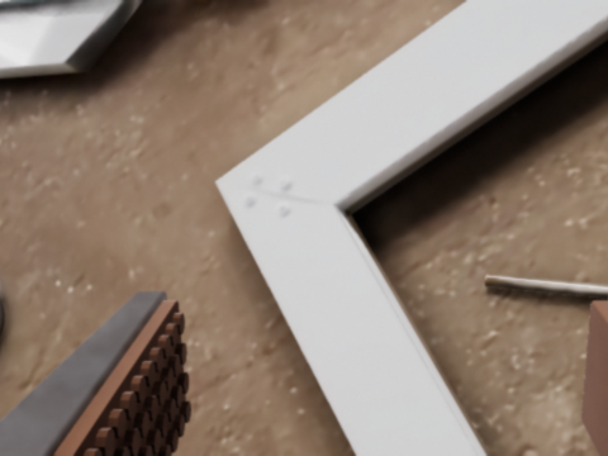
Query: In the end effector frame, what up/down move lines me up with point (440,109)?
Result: 0.8 cm up
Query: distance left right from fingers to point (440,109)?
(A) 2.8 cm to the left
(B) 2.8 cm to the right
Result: B
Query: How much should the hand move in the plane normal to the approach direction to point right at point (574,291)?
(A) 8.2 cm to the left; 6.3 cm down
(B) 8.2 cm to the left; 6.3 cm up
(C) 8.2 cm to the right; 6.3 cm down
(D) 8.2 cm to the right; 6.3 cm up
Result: C
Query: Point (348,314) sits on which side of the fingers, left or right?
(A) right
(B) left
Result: B
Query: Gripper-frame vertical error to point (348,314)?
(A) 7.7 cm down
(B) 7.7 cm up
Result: A
